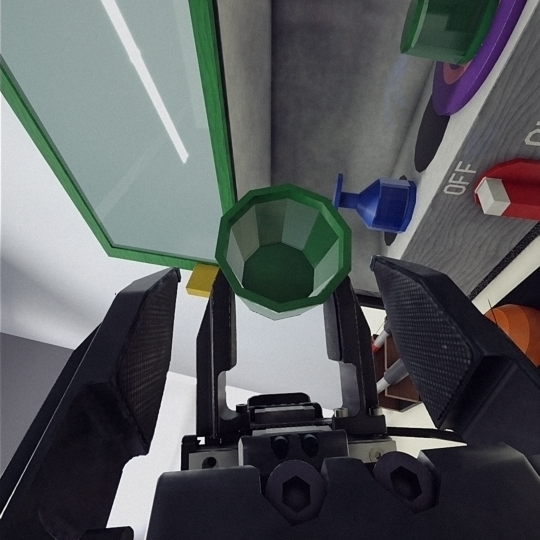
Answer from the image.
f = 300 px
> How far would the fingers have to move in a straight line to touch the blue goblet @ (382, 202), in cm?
17.6 cm
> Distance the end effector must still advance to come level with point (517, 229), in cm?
9.0 cm
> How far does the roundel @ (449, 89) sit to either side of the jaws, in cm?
12.6 cm to the right
